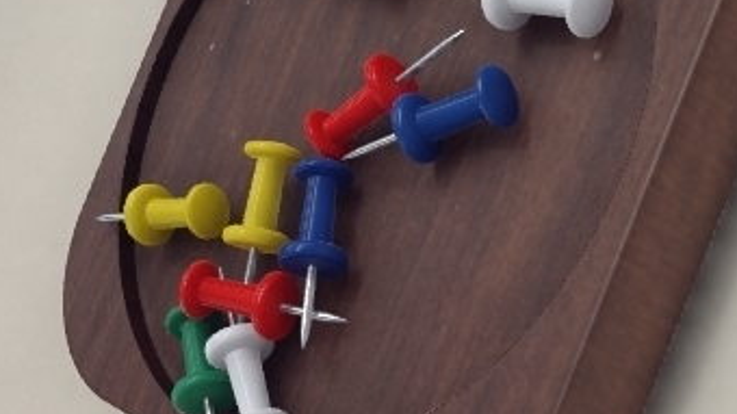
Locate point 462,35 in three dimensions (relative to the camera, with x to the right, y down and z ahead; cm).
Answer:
(1.1, -1.9, 15.3)

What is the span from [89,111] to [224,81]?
50 mm

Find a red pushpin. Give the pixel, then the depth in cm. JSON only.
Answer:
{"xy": [267, 315], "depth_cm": 15.0}

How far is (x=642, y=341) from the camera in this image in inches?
5.12

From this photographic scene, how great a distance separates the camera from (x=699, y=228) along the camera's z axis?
0.132 metres

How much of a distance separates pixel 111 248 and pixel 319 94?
0.037 meters

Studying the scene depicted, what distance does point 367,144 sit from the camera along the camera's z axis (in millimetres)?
158

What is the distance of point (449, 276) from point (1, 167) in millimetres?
120

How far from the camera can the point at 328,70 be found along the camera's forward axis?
167 mm

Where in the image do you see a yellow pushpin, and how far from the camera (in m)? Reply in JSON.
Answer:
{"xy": [150, 213], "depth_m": 0.172}

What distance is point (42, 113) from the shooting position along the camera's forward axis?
0.765 feet

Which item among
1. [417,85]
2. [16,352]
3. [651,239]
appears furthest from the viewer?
[16,352]

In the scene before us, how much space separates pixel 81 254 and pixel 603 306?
0.284 feet

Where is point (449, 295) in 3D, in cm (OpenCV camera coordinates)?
(0.9, 0.9, 14.1)

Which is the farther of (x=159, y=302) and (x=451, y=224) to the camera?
(x=159, y=302)

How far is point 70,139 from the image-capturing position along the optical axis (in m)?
0.224

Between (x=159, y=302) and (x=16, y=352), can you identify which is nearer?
(x=159, y=302)

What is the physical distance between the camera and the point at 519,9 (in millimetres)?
142

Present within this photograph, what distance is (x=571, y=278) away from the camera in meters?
0.128
